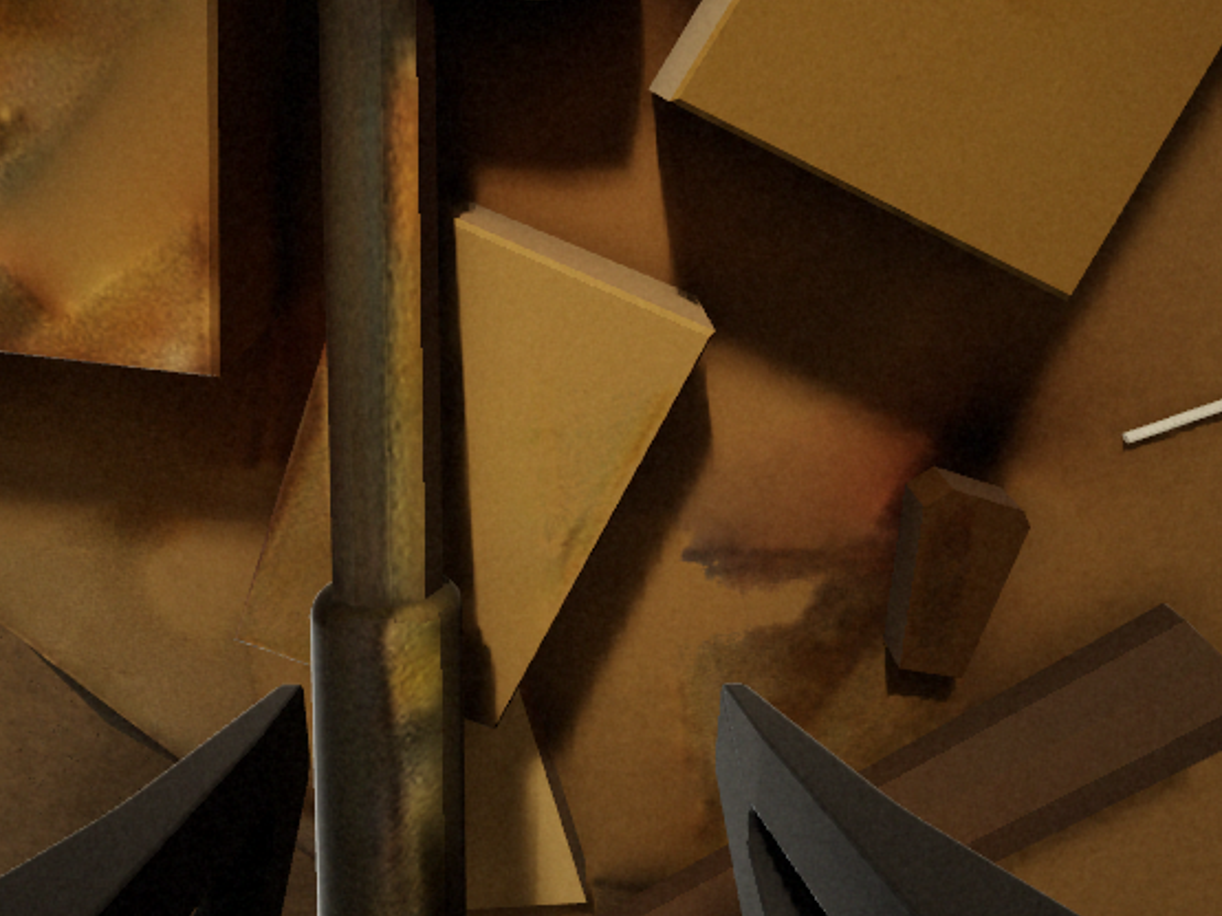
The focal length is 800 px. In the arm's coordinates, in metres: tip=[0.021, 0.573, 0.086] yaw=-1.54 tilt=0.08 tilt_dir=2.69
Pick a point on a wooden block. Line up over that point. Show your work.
Wooden block: pixel (5, 111)
Going straight down, the gripper lands at: (530, 429)
Error right in the picture ~ -0.100 m
Error up in the picture ~ 0.073 m
Picture right, in the arm's axes = (cos(yaw), sin(yaw)) = (cos(-1.54), sin(-1.54)) = (0.031, -1.000)
Picture up, in the arm's axes = (-sin(yaw), cos(yaw)) = (1.000, 0.031)
Move = error right * picture right + error up * picture up = -0.100 * (0.031, -1.000) + 0.073 * (1.000, 0.031) = (0.070, 0.102) m
Goal = tip + move = (0.021, 0.573) + (0.070, 0.102) = (0.091, 0.675) m
Length of the move = sqrt(0.070**2 + 0.102**2) = 0.124 m
Already lined up (within 0.02 m)? 0.124 >= 0.02, so no
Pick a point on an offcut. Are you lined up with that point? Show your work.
Offcut: pixel (952, 611)
Going straight down, the gripper lands at: (530, 429)
Error right in the picture ~ 0.117 m
Error up in the picture ~ -0.063 m
Picture right, in the arm's axes = (cos(yaw), sin(yaw)) = (cos(-1.54), sin(-1.54)) = (0.031, -1.000)
Picture up, in the arm's axes = (-sin(yaw), cos(yaw)) = (1.000, 0.031)
Move = error right * picture right + error up * picture up = 0.117 * (0.031, -1.000) + (-0.063) * (1.000, 0.031) = (-0.059, -0.119) m
Goal = tip + move = (0.021, 0.573) + (-0.059, -0.119) = (-0.038, 0.454) m
Length of the move = sqrt((-0.059)**2 + (-0.119)**2) = 0.133 m
Lined up (within 0.02 m)? 0.133 >= 0.02, so no
